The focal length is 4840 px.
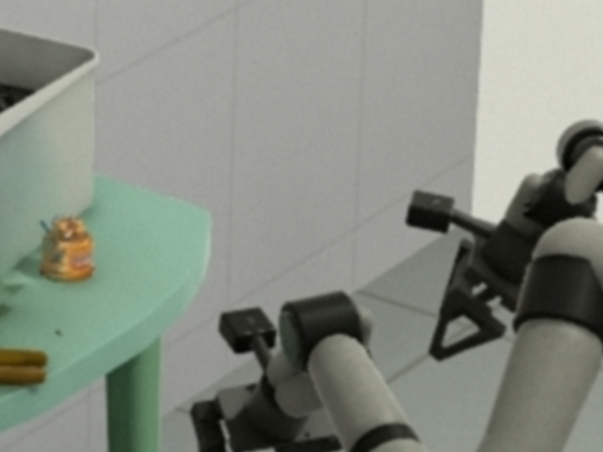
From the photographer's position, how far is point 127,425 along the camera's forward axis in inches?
208.63

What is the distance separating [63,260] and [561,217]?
0.68 m

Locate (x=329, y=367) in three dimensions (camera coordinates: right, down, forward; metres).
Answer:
(0.024, 0.124, 4.228)

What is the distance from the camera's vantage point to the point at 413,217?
4.65 meters

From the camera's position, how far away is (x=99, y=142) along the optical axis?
20.130 ft

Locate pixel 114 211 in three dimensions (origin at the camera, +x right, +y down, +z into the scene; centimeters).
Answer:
(-20.2, -1.6, 522.4)

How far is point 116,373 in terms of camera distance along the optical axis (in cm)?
527.9

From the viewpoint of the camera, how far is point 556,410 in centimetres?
410.5

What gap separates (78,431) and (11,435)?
6.16 inches

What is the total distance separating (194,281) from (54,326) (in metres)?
0.21

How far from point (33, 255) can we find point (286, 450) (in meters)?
0.78

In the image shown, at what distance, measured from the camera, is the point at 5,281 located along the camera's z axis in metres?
5.06

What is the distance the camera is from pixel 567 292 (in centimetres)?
413.6

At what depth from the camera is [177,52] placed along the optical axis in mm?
6237
